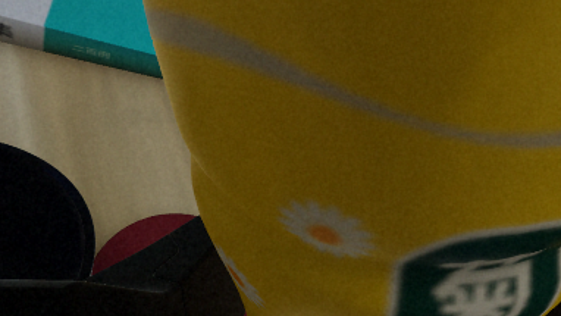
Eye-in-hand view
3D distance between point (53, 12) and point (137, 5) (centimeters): 6.0
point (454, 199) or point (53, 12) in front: point (454, 199)
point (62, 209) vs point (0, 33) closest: point (62, 209)
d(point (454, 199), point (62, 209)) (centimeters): 15.4
